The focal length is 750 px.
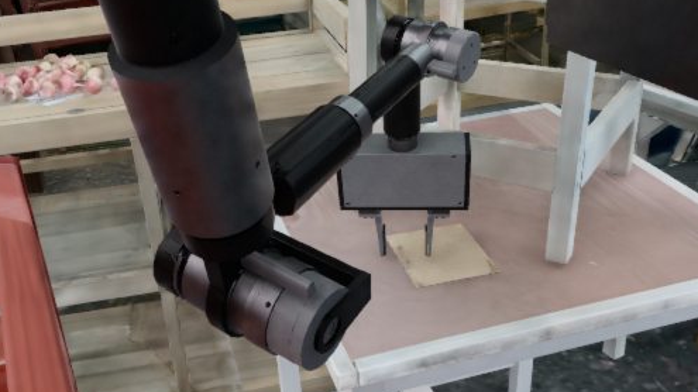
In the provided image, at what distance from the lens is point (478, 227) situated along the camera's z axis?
1.036 metres

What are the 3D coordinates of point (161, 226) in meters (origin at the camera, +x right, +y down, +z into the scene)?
(-0.353, 0.057, 1.398)

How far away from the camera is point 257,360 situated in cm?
169.0

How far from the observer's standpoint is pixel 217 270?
1.544 feet

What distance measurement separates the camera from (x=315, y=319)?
0.467m

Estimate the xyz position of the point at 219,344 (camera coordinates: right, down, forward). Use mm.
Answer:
(-303, 348, 1745)

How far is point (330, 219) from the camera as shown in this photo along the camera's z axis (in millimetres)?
1077

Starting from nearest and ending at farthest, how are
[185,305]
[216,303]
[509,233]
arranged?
[216,303] < [509,233] < [185,305]

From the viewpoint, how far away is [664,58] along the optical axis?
358mm

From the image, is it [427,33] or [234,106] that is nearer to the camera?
[234,106]

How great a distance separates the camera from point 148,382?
1633 mm

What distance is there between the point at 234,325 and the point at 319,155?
0.168m

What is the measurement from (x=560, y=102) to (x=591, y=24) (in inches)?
31.20

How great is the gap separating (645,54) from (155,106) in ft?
0.786

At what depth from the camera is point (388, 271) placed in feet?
3.117

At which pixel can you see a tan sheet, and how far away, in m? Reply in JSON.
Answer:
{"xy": [454, 246], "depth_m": 0.993}

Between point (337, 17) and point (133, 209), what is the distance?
2.097 feet

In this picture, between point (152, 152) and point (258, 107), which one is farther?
point (258, 107)
